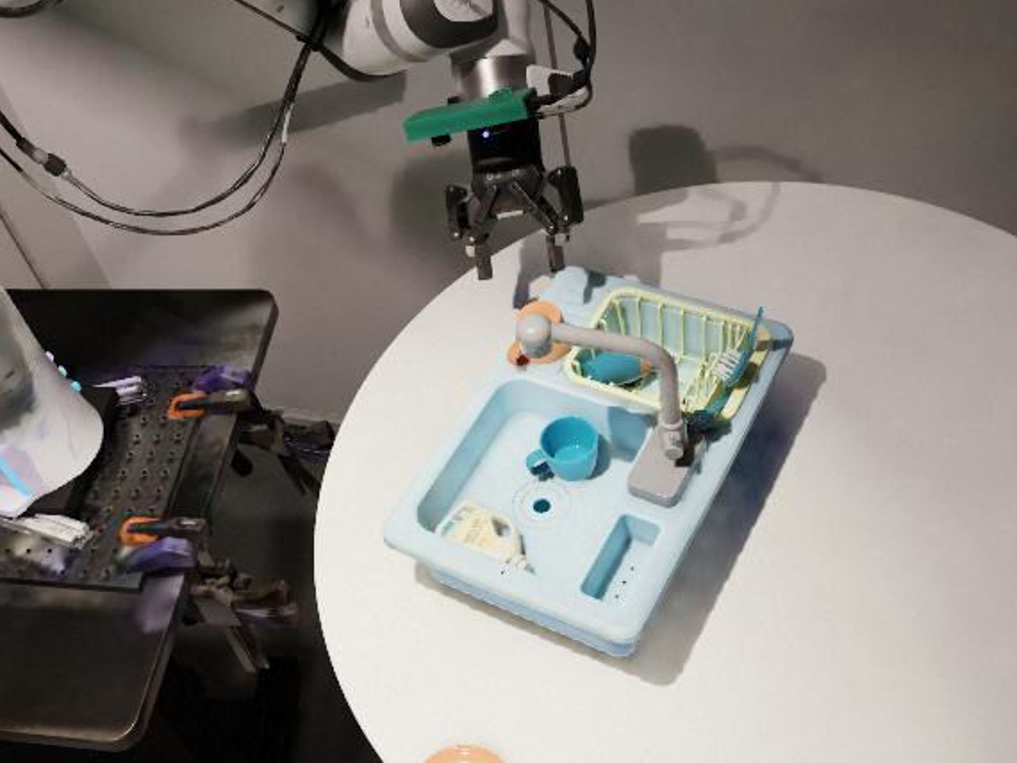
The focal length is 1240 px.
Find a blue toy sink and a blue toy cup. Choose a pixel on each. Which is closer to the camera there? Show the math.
Blue toy sink: pixel (623, 514), depth ≈ 114.3 cm
Blue toy cup: pixel (564, 448), depth ≈ 127.6 cm
Compare the depths: 114.3 < 127.6
Answer: blue toy sink
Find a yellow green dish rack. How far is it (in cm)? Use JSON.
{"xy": [725, 416], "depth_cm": 118.8}
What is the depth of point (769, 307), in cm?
141.0
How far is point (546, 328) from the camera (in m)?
1.05
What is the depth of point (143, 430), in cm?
143.4
